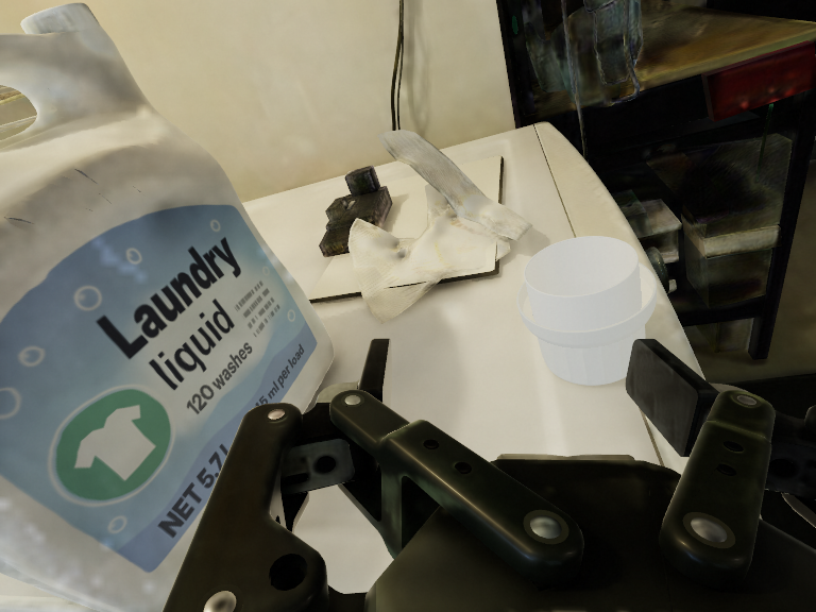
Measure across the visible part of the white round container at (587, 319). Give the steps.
True size ≈ 8.5 cm
Opposite edges: (562, 379), (605, 237)
Size in pixels = sqrt((605 - 562)^2 + (379 - 237)^2) = 148 px
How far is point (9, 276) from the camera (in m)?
0.158
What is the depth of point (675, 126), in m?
1.270
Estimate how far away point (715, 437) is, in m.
0.089
